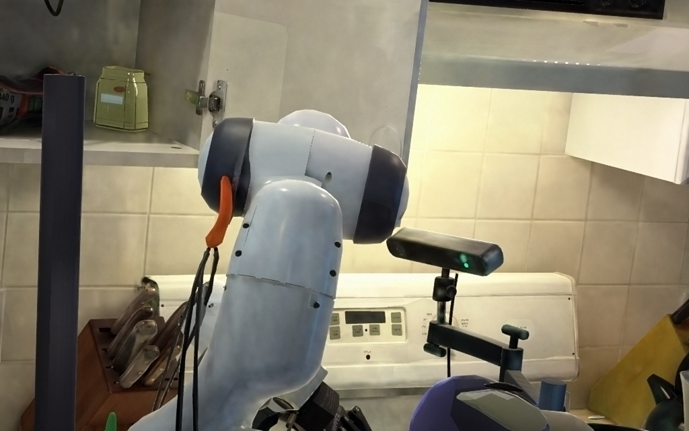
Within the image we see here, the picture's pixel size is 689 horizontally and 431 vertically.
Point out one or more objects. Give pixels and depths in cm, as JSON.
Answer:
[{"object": "knife", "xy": [140, 363], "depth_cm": 249.4}, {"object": "container", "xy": [112, 91], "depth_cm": 266.6}]

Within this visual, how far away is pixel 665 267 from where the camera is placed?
331.9cm

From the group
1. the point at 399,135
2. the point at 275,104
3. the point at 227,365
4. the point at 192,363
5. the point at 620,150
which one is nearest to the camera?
the point at 227,365

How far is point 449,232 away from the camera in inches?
121.65

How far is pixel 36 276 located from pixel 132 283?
0.497 feet

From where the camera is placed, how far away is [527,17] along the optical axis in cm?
270.1

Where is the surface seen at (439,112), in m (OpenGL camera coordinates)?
(0.152, 0.165, -3.035)

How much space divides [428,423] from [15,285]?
1443 millimetres

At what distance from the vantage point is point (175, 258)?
9.402 feet

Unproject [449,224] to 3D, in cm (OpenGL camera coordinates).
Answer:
(17.1, -1.5, -308.7)

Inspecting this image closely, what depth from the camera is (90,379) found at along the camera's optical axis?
8.481 feet

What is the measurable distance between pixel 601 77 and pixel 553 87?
78 mm

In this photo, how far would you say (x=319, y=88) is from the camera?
7.720 feet

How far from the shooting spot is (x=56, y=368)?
1455mm

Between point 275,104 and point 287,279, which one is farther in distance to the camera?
point 275,104

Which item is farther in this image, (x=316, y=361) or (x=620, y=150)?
(x=620, y=150)

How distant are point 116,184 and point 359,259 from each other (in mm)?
440

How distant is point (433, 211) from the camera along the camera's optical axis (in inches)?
120.76
